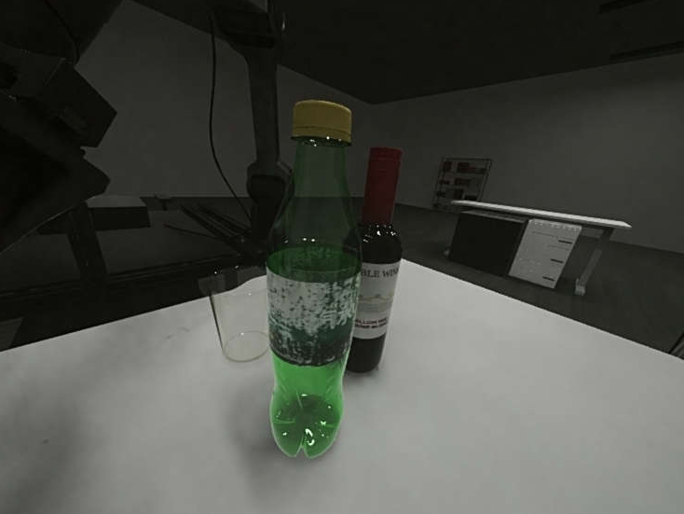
Input: Which is nearest the camera out of the surface at <355, 438> and the green soda bottle at pixel <321, 200>?
Output: It looks like the green soda bottle at pixel <321, 200> is nearer.
Input: Estimate the distance from the camera to the surface at <277, 113>.
Output: Maybe 444 millimetres.
Input: Find the depth of the surface at <512, 455>.
Output: Depth: 194 millimetres.
Input: How far is the surface at <545, 412> from where the picture was taken?
Output: The camera is 235 millimetres from the surface at <545, 412>.
Input: Would you say the surface at <25, 190> sits under 200 millimetres away from the camera? Yes or no?
Output: yes
Input: Could you estimate how far the surface at <26, 481> is from the camera?
Output: 151 millimetres from the camera.
